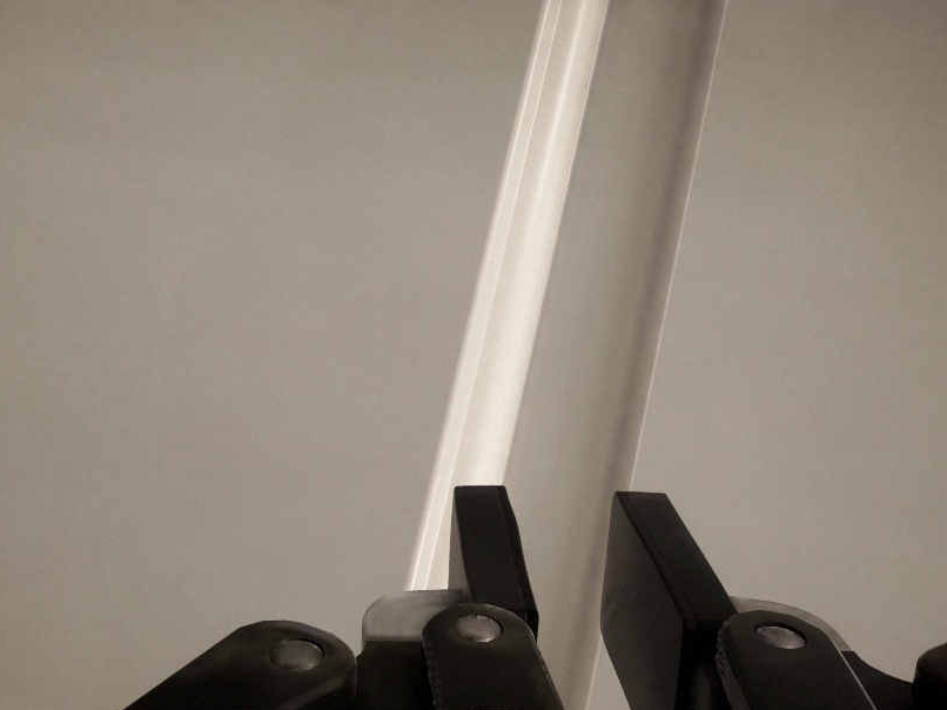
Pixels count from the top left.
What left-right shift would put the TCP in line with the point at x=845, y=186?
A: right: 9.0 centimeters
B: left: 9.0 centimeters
A
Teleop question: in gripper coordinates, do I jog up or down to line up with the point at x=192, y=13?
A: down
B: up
B
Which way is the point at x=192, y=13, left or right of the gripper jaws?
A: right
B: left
B
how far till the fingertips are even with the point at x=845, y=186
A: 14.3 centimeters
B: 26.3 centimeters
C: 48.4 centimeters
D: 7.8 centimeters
A
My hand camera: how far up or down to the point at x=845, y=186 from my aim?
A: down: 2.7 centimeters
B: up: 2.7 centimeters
B
